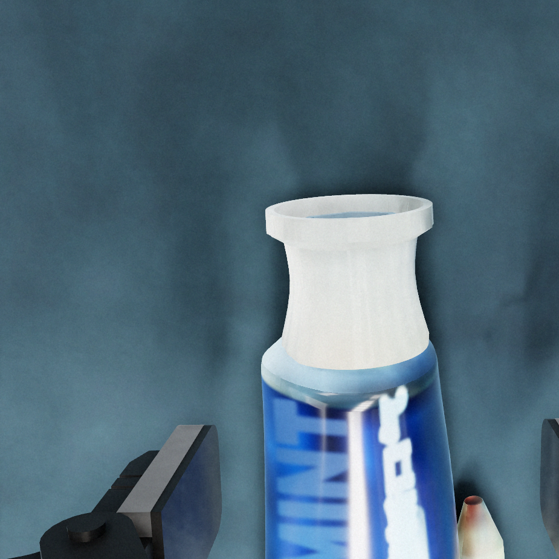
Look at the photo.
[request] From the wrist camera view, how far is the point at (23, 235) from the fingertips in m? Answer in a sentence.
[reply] The Euclidean distance from the gripper fingertips to the point at (23, 235) is 0.092m.
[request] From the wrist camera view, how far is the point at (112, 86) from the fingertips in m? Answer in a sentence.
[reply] The Euclidean distance from the gripper fingertips to the point at (112, 86) is 0.097m.
